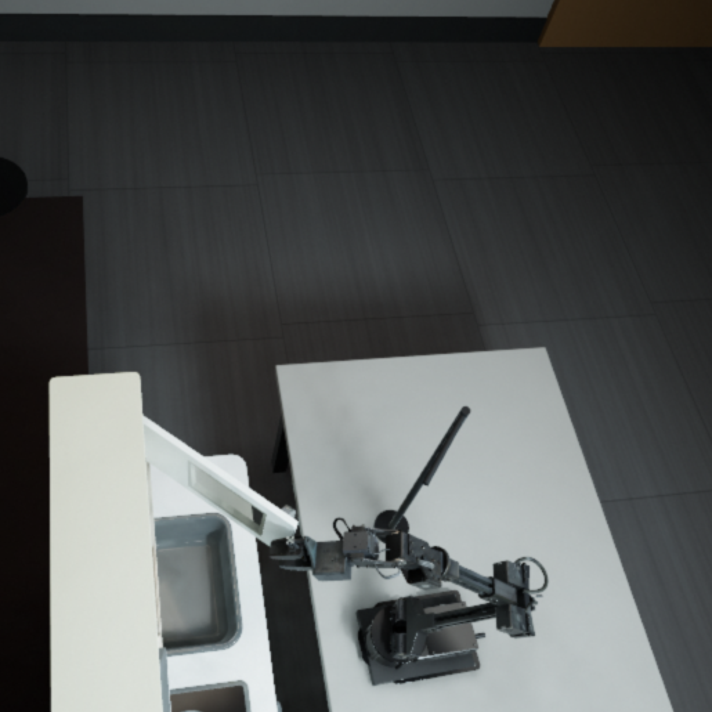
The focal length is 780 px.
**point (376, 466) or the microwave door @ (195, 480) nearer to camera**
the microwave door @ (195, 480)

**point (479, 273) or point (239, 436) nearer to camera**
point (239, 436)

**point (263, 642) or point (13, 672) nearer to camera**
point (263, 642)

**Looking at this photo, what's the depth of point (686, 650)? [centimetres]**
199 centimetres

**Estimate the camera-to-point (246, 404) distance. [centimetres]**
214 centimetres

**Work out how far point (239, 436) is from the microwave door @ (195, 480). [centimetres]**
102 centimetres

